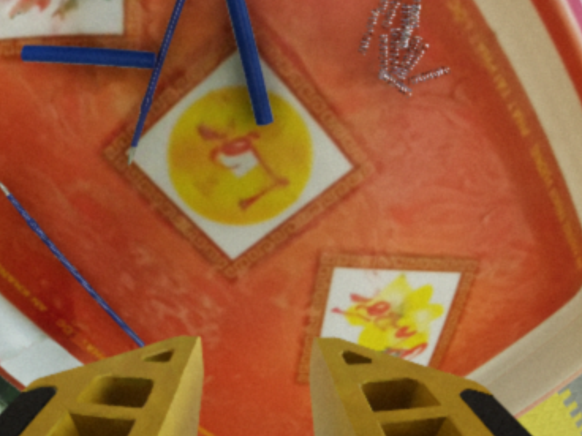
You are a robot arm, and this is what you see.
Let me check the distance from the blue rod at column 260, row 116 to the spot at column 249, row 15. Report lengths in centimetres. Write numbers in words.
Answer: Four centimetres.
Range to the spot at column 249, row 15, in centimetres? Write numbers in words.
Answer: Sixteen centimetres.
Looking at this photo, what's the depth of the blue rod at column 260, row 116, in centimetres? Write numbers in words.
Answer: Seventeen centimetres.
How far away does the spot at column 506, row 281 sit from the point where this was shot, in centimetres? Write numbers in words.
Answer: Twenty-two centimetres.
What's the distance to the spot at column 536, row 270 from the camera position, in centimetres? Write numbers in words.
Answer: Twenty-two centimetres.
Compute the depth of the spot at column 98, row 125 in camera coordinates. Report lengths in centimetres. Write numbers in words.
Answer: Seventeen centimetres.
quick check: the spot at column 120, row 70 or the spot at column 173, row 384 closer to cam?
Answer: The spot at column 173, row 384.
